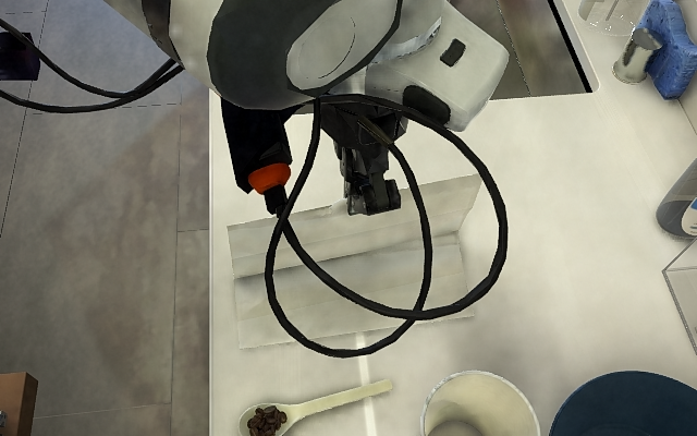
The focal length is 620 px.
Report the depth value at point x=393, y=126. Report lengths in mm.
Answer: approx. 418 millimeters
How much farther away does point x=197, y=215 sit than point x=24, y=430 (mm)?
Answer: approx. 994 millimeters
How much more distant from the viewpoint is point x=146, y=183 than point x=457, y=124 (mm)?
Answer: approx. 1376 millimeters
